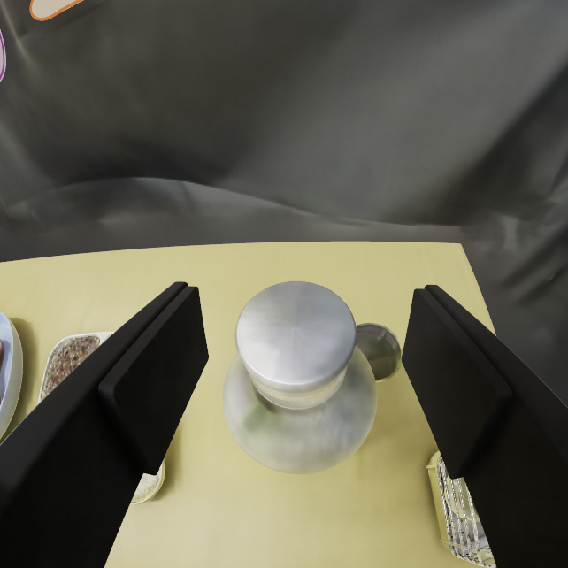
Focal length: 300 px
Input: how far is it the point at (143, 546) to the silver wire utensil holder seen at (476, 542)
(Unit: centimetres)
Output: 25.4
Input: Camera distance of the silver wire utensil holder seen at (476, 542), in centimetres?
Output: 10.1
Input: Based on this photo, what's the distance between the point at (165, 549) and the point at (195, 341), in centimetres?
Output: 24.0
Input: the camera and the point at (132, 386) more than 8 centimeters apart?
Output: nope
